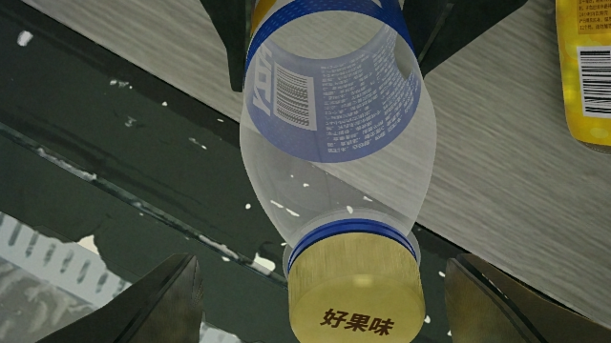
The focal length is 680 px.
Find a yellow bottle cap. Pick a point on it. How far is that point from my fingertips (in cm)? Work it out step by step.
Where the fingertips would meet: at (324, 246), depth ≈ 14.4 cm
Yellow bottle cap: at (385, 302), depth ≈ 14.3 cm
Ahead = object depth − fingertip depth = 14.3 − 14.4 = -0.1 cm
Right of the fingertips ≈ 1.3 cm
Down from the fingertips ≈ 1.2 cm
Straight-line distance = √(ahead² + right² + down²) = √((-0.1)² + 1.3² + 1.2²) = 1.8 cm
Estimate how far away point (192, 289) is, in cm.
14.3
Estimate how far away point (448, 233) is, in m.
0.375
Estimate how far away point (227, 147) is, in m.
0.369
